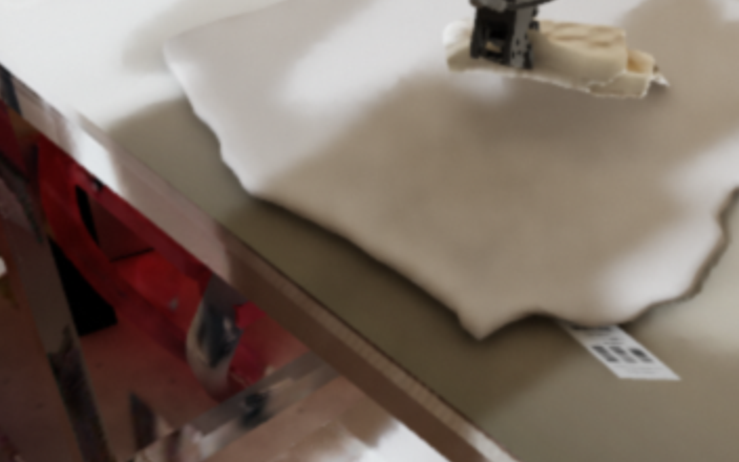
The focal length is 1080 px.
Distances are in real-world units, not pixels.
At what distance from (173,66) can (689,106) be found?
38.2 cm

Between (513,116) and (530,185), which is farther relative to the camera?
(513,116)

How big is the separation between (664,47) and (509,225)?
0.884 ft

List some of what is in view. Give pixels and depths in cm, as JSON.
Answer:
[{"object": "small cream cloth", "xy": [555, 53], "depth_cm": 66.3}]

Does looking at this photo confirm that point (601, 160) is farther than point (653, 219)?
Yes

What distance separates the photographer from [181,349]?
173.4 cm

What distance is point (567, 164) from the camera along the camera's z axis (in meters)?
0.694

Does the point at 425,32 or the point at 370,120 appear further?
the point at 425,32

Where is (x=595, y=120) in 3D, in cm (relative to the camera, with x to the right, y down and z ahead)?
(15.6, -7.6, 73.8)

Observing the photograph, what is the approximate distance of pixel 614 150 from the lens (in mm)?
707

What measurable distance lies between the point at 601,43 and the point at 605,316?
0.648 feet

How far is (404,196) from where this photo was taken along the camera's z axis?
2.202ft

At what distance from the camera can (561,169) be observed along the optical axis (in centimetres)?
69.1

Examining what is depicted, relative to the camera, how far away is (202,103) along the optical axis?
0.772 m

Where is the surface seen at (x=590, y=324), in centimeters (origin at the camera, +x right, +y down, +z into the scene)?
(12.0, 5.0, 58.0)

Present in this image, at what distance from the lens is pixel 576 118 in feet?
2.430

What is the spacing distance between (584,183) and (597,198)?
0.017 meters

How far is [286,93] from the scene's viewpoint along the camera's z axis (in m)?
0.780
